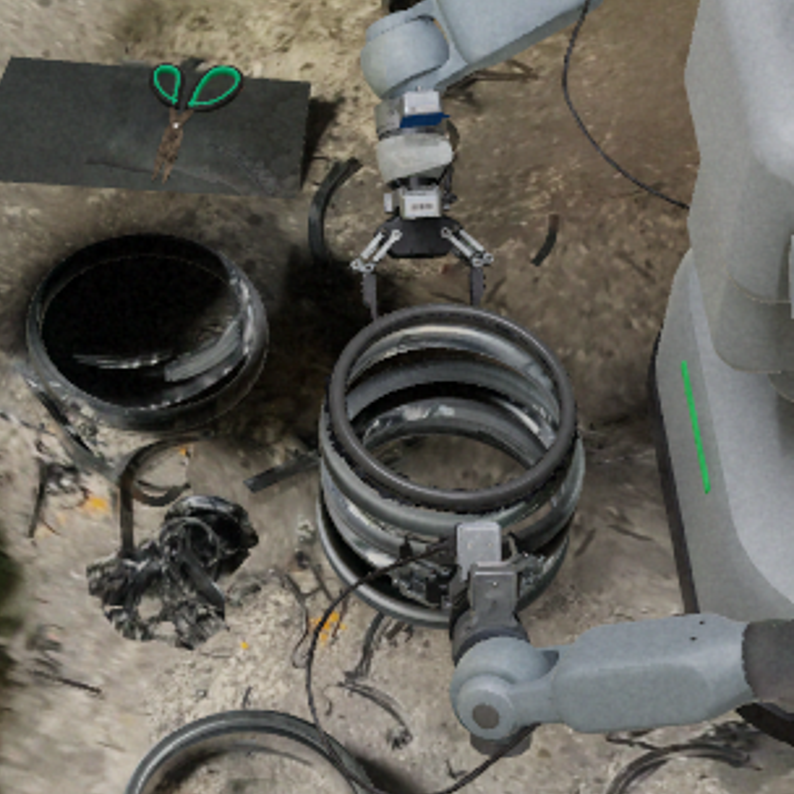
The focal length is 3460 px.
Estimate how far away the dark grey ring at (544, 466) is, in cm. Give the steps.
Real size: about 25.5 cm
Edge pixels: (323, 410), (577, 410)
Size in the image = 577 - 323 = 254 px
Depth = focal length * real size / size in the image = 3460 * 25.5 / 254 = 347.4 cm
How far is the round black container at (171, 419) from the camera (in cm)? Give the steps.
Real size: about 26.5 cm
Edge pixels: (26, 333), (269, 333)
Size in the image = 269 - 26 = 243 px
Depth = focal length * real size / size in the image = 3460 * 26.5 / 243 = 377.3 cm
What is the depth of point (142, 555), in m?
3.629
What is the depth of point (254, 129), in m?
3.981
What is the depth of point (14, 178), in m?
3.945
